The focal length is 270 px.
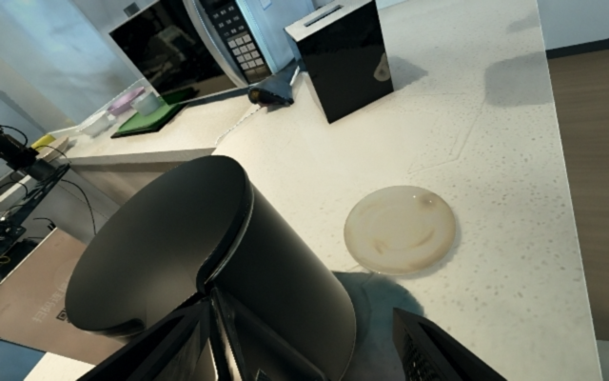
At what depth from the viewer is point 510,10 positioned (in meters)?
0.522

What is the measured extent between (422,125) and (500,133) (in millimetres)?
98

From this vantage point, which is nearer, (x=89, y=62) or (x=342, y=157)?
(x=342, y=157)

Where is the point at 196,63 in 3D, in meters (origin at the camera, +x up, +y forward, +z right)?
(0.361, 0.776, -0.307)

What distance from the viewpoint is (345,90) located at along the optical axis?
473mm

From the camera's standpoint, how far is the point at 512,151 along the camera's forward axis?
0.311 metres

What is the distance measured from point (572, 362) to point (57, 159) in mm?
1730

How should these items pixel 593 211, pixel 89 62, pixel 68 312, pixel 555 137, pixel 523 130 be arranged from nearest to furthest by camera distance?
1. pixel 68 312
2. pixel 555 137
3. pixel 523 130
4. pixel 593 211
5. pixel 89 62

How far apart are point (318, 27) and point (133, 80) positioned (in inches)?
62.47

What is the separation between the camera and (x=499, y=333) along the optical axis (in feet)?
0.683

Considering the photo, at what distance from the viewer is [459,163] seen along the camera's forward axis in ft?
1.084

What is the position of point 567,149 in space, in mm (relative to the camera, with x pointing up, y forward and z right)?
(178, 1173, 1129)

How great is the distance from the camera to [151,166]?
3.006ft

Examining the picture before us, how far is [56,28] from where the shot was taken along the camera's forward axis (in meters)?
1.292

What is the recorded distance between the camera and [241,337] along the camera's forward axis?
0.447ft

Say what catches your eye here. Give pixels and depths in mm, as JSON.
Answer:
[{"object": "grey container", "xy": [147, 107], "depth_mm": 1002}, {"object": "black bin", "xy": [343, 62], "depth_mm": 443}, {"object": "white bowl", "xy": [102, 119], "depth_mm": 1242}, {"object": "white saucer", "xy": [383, 225], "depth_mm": 308}, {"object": "grey tube", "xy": [283, 79], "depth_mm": 694}, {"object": "green tray", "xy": [133, 125], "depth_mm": 1012}]

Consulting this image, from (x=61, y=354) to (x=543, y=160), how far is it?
543 millimetres
